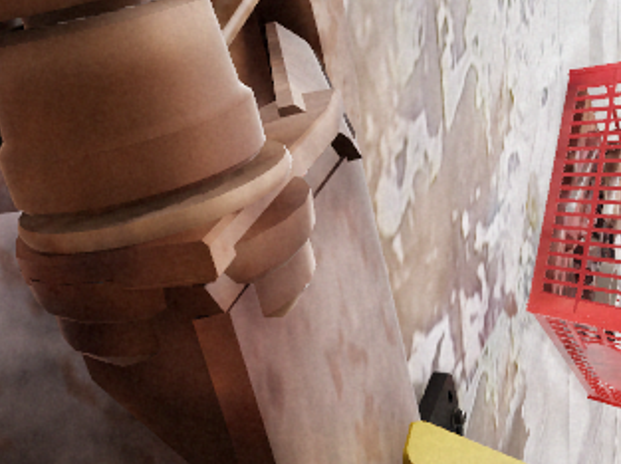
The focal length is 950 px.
### Please tell me the depth of point <237, 50> as seen from the camera.
A. 31.0 centimetres B. 4.6 centimetres C. 8.7 centimetres D. 16.4 centimetres
A

### Please tell me the depth of the brown bushing at <127, 80> as seen from the camera.
A. 1.8 centimetres B. 6.2 centimetres C. 11.5 centimetres D. 3.4 centimetres
C

### Please tell me the depth of point <620, 272> as seen from the camera.
A. 141.5 centimetres B. 98.2 centimetres C. 203.9 centimetres
B

### Please tell me the depth of point <306, 395> as seen from the camera.
A. 13.5 centimetres B. 138.3 centimetres C. 63.6 centimetres D. 29.3 centimetres
A

### Please tell me the depth of point <137, 340> as seen from the camera.
A. 8.4 centimetres B. 12.1 centimetres
B

